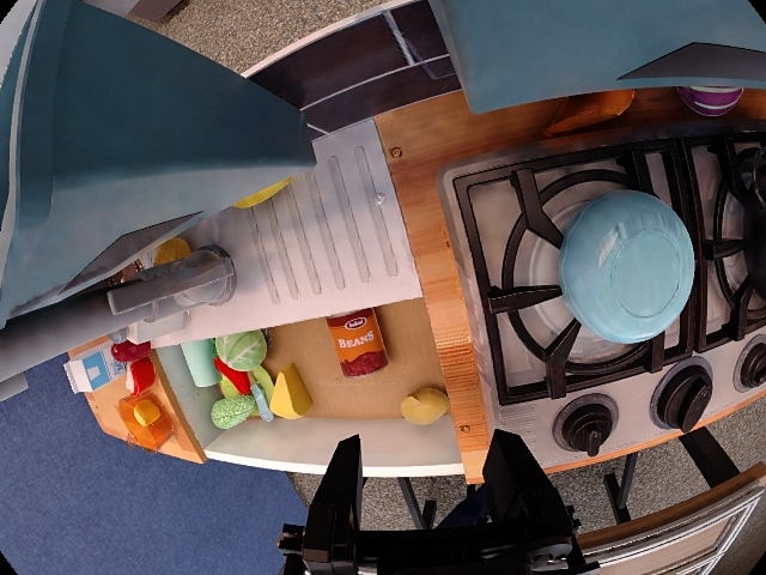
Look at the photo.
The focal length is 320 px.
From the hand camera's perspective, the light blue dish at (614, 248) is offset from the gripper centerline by eight centimetres up.
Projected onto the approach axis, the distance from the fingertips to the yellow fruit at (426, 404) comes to thirteen centimetres.
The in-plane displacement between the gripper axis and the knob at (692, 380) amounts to eighteen centimetres to the right and one centimetre up.
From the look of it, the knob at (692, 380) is thirteen centimetres from the camera.
